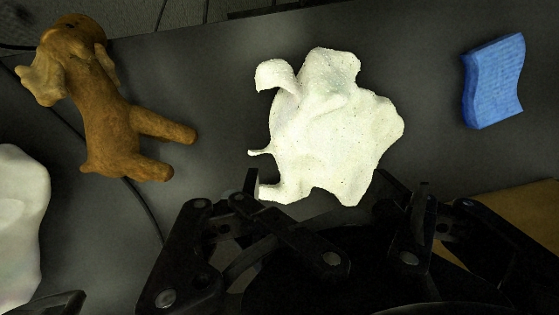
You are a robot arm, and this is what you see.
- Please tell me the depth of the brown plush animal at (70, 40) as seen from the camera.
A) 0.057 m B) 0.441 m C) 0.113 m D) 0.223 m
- D) 0.223 m
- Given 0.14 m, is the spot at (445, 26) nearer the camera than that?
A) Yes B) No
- B) No
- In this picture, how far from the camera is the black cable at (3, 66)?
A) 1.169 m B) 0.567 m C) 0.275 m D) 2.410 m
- C) 0.275 m
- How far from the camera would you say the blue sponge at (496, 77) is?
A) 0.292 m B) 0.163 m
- A) 0.292 m
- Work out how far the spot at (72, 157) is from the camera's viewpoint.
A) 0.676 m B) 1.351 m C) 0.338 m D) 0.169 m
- C) 0.338 m
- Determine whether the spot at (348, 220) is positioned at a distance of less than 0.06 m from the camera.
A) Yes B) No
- B) No
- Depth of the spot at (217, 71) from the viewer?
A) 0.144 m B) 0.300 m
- B) 0.300 m
